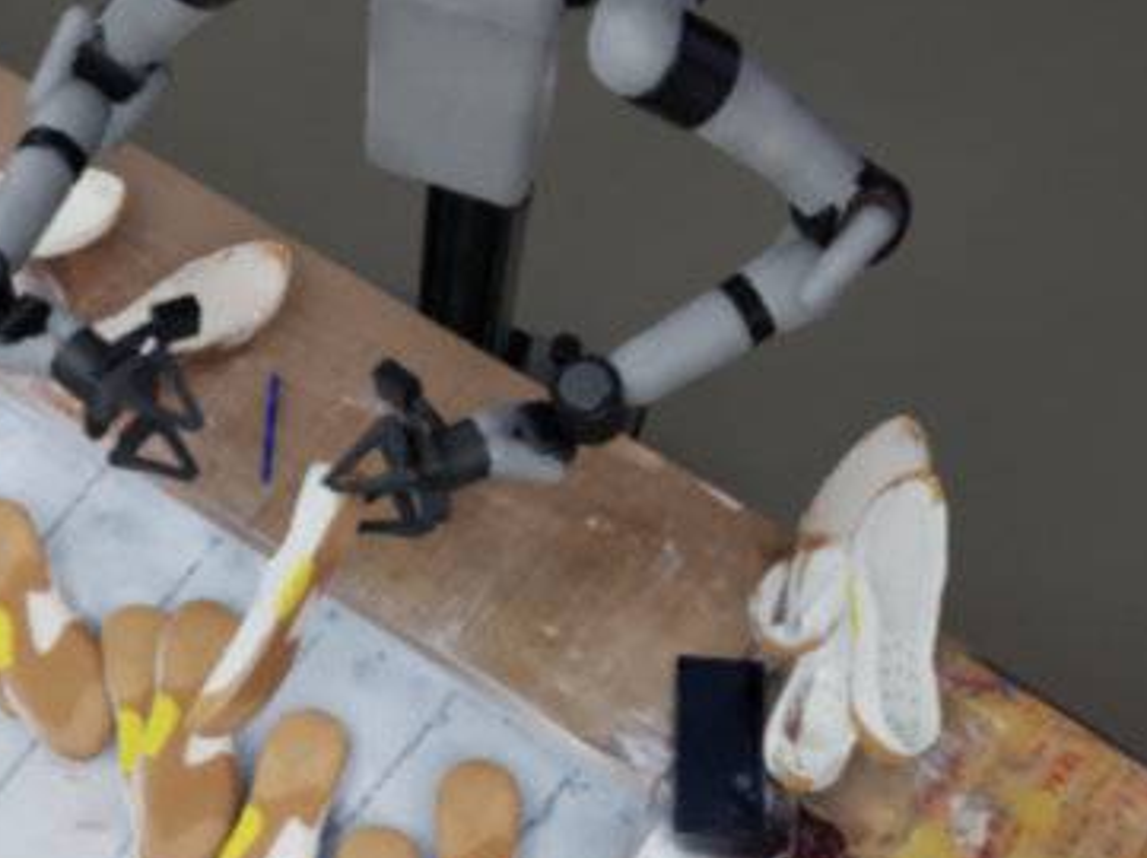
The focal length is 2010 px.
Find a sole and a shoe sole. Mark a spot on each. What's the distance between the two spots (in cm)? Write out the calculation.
Sole: at (39, 640), depth: about 185.2 cm
Shoe sole: at (293, 595), depth: about 165.3 cm
Gap in the image plane: about 25.7 cm
Depth gap = 185.2 - 165.3 = 19.9 cm
Total distance = sqrt(gap in the image plane^2 + depth gap^2) = sqrt(25.7^2 + 19.9^2) = 32.5 cm
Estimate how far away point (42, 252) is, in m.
2.050
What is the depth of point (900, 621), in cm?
184.5
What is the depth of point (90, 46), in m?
1.857
